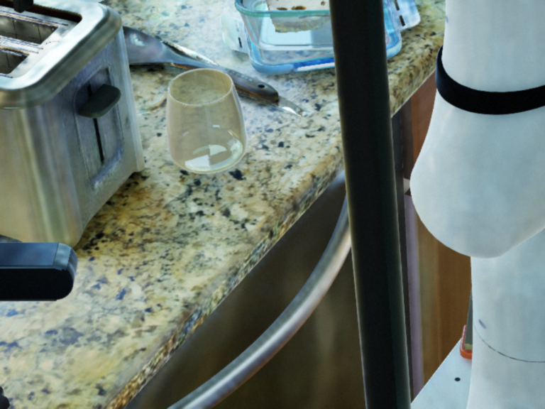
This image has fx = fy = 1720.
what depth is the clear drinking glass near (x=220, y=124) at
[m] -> 1.74 m
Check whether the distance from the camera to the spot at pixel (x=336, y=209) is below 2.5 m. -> yes
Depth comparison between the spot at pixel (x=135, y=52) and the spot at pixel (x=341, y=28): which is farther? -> the spot at pixel (x=135, y=52)
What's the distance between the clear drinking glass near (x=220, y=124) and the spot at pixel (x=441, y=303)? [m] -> 0.62 m
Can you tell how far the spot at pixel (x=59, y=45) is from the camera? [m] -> 1.63 m
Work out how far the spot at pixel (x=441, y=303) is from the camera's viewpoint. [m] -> 2.26 m
